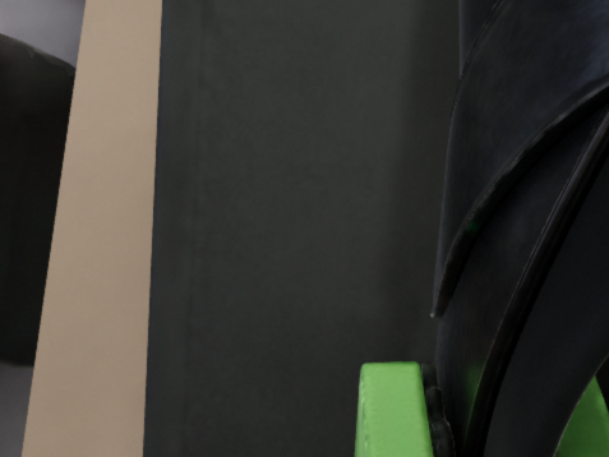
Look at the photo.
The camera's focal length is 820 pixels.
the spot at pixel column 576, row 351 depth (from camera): 66 mm.
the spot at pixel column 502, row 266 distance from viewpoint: 78 mm.
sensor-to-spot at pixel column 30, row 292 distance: 693 mm.
